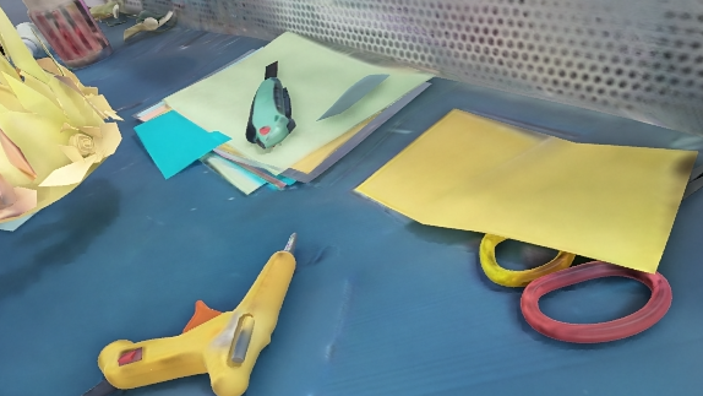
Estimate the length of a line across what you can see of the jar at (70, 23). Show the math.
Physical size ≈ 8.7 cm
Endpoints: (45, 39), (89, 12)
Size in pixels = √((89 - 45)² + (39 - 12)²) = 52 px
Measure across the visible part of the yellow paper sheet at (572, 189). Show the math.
Physical size ≈ 22.8 cm
Endpoints: (399, 152), (677, 212)
Size in pixels = √((677 - 399)² + (212 - 152)²) = 284 px
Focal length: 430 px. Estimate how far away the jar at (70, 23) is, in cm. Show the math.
Depth = focal length · physical size / size in pixels = 430 · 8.7 / 52 = 71.9 cm
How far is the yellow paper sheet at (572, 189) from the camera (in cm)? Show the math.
Depth = focal length · physical size / size in pixels = 430 · 22.8 / 284 = 34.5 cm
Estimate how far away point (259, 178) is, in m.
0.413
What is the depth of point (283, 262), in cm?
29.5
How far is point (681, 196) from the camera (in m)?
0.290
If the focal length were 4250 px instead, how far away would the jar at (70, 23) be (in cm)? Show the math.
Depth = focal length · physical size / size in pixels = 4250 · 8.7 / 52 = 711.1 cm
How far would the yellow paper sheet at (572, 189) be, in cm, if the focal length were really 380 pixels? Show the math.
Depth = focal length · physical size / size in pixels = 380 · 22.8 / 284 = 30.5 cm
